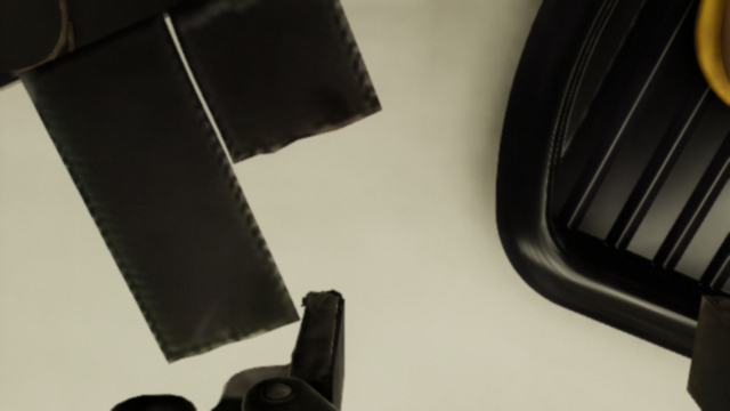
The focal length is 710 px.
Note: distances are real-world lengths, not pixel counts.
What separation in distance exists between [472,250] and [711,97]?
85 mm

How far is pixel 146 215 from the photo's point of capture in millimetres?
231

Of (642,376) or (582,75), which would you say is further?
(642,376)

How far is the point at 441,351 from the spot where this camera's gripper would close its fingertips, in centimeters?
7.5

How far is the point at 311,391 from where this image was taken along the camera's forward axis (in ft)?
0.38

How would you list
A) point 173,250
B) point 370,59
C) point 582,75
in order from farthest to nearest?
point 173,250 > point 370,59 > point 582,75

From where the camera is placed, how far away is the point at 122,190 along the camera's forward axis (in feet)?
0.75

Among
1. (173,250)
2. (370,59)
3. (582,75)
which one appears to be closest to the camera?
(582,75)

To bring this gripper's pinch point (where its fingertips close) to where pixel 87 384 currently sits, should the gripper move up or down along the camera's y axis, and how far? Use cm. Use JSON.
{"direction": "down", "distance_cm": 3.6}

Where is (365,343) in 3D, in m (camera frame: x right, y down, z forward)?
(0.000, 0.047, 0.243)

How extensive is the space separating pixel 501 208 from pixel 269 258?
0.08m

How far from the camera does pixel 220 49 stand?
0.21 metres

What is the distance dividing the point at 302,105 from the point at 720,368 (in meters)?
0.13

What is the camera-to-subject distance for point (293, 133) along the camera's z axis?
220mm

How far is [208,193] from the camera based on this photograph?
22.8 centimetres

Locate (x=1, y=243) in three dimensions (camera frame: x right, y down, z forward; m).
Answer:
(-0.121, 0.013, 0.236)

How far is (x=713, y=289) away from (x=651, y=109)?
0.06m

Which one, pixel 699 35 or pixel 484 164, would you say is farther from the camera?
pixel 484 164

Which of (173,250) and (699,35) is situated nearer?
(699,35)

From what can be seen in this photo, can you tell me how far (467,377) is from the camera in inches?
9.68

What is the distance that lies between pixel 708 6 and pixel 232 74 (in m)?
0.14

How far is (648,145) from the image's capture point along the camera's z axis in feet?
0.71

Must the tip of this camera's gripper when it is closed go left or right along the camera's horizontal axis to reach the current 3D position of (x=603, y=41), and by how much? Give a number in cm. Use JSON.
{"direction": "right", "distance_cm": 2.8}

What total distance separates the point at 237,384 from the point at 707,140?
16.3 cm

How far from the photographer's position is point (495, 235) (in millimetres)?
229

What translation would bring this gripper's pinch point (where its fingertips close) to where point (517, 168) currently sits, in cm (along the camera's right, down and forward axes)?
(0.6, -3.7, 2.0)

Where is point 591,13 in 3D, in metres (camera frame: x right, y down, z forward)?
(0.057, -0.048, 0.177)
